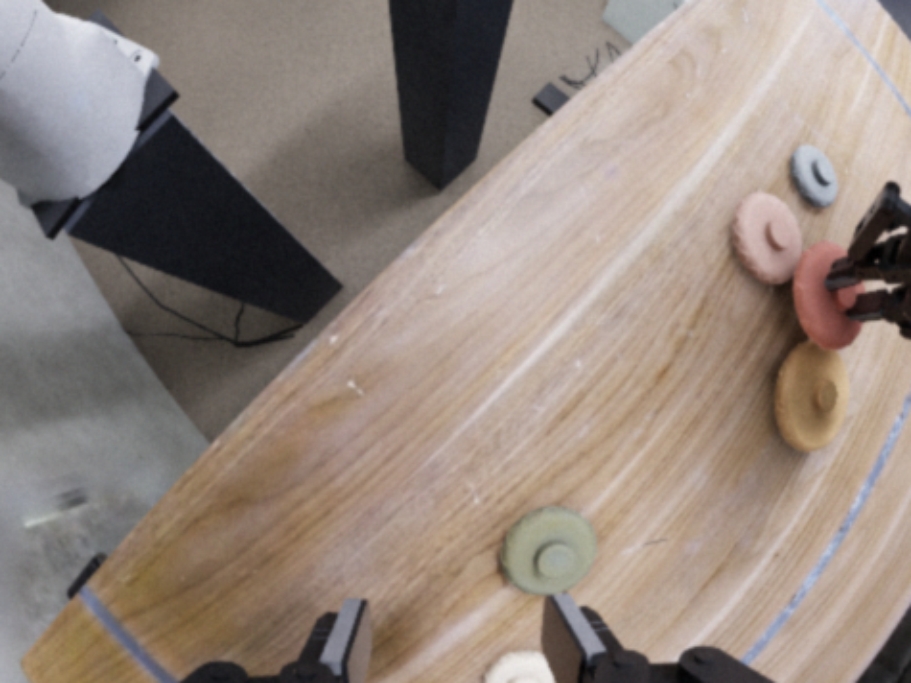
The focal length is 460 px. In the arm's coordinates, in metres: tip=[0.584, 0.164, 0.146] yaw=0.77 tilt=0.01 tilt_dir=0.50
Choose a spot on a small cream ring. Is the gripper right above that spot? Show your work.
Small cream ring: pixel (532, 682)
Spot straight below the gripper: (440, 487)
Error right in the picture ≈ 0.065 m
Error up in the picture ≈ -0.148 m
Picture right, in the arm's axes = (cos(yaw), sin(yaw)) = (cos(0.77), sin(0.77)) = (0.718, 0.696)
Picture up, in the arm's axes = (-sin(yaw), cos(yaw)) = (-0.696, 0.718)
Move = error right × picture right + error up × picture up = 0.065 × (0.718, 0.696) + (-0.148) × (-0.696, 0.718) = (0.150, -0.061) m
Goal = tip + move = (0.584, 0.164) + (0.150, -0.061) = (0.734, 0.103) m
Length of the move = √(0.150² + (-0.061)²) = 0.162 m
Lined up (within 0.02 m)? 0.162 ≥ 0.02, so no
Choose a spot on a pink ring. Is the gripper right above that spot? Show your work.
Pink ring: pixel (756, 229)
Spot straight below the gripper: (440, 487)
Error right in the picture ≈ 0.247 m
Error up in the picture ≈ 0.180 m
Picture right, in the arm's axes = (cos(yaw), sin(yaw)) = (cos(0.77), sin(0.77)) = (0.718, 0.696)
Picture up, in the arm's axes = (-sin(yaw), cos(yaw)) = (-0.696, 0.718)
Move = error right × picture right + error up × picture up = 0.247 × (0.718, 0.696) + 0.180 × (-0.696, 0.718) = (0.052, 0.301) m
Goal = tip + move = (0.584, 0.164) + (0.052, 0.301) = (0.636, 0.465) m
Length of the move = √(0.052² + 0.301²) = 0.305 m
Lined up (within 0.02 m)? 0.305 ≥ 0.02, so no
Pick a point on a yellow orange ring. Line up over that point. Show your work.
Yellow orange ring: pixel (810, 415)
Spot straight below the gripper: (440, 487)
Error right in the picture ≈ 0.298 m
Error up in the picture ≈ 0.031 m
Picture right, in the arm's axes = (cos(yaw), sin(yaw)) = (cos(0.77), sin(0.77)) = (0.718, 0.696)
Picture up, in the arm's axes = (-sin(yaw), cos(yaw)) = (-0.696, 0.718)
Move = error right × picture right + error up × picture up = 0.298 × (0.718, 0.696) + 0.031 × (-0.696, 0.718) = (0.192, 0.230) m
Goal = tip + move = (0.584, 0.164) + (0.192, 0.230) = (0.776, 0.394) m
Length of the move = √(0.192² + 0.230²) = 0.300 m
Lined up already (within 0.02 m)? 0.300 ≥ 0.02, so no
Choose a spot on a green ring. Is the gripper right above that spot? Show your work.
Green ring: pixel (545, 559)
Spot straight below the gripper: (440, 487)
Error right in the picture ≈ 0.066 m
Error up in the picture ≈ -0.044 m
Picture right, in the arm's axes = (cos(yaw), sin(yaw)) = (cos(0.77), sin(0.77)) = (0.718, 0.696)
Picture up, in the arm's axes = (-sin(yaw), cos(yaw)) = (-0.696, 0.718)
Move = error right × picture right + error up × picture up = 0.066 × (0.718, 0.696) + (-0.044) × (-0.696, 0.718) = (0.078, 0.014) m
Goal = tip + move = (0.584, 0.164) + (0.078, 0.014) = (0.662, 0.178) m
Length of the move = √(0.078² + 0.014²) = 0.079 m
Lined up (within 0.02 m)? 0.079 ≥ 0.02, so no
